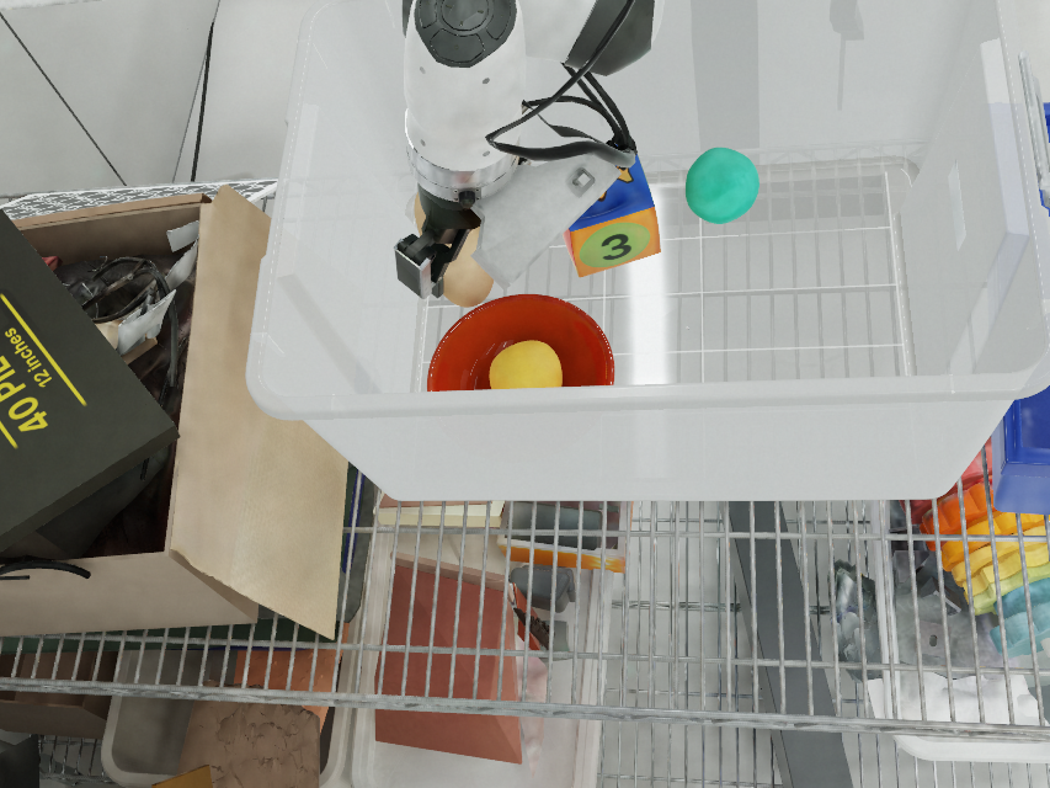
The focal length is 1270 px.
Prompt: Planning a pinch grasp on the teal ball near (724, 182): how wide is it (millimeters)?
Response: 64 millimetres.

Prompt: When you look at this photo, can you tell me which of the two, the black box near (19, 403) or the teal ball near (724, 182), is positioned farther away from the camera that took it?
Response: The teal ball.

